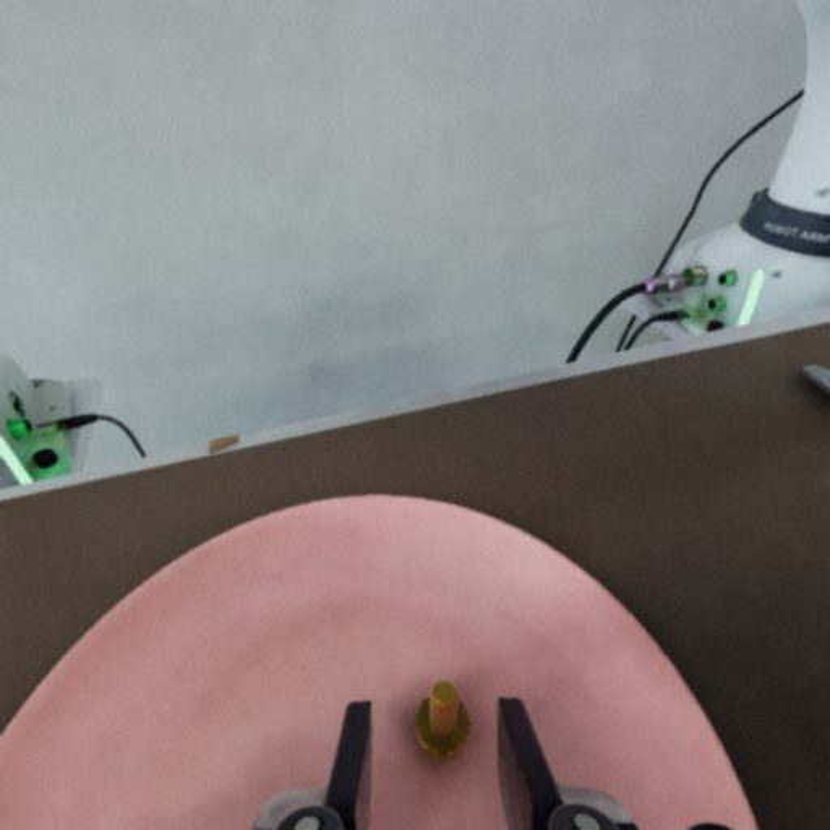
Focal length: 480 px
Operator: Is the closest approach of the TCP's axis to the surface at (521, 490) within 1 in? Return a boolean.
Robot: false
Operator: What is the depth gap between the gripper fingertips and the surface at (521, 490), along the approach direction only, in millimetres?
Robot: 112 mm or so.
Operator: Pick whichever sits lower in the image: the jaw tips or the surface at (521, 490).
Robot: In the image, the jaw tips appear lower than the surface at (521, 490).
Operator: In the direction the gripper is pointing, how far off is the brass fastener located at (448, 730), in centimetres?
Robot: Approx. 1.8 cm.
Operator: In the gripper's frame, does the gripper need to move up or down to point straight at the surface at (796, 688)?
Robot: Move down.
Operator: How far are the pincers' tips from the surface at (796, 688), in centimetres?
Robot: The gap is 13.4 cm.
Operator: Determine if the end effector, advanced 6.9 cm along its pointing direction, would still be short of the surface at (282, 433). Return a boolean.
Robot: true
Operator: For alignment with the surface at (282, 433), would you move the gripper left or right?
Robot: Left, no doubt.
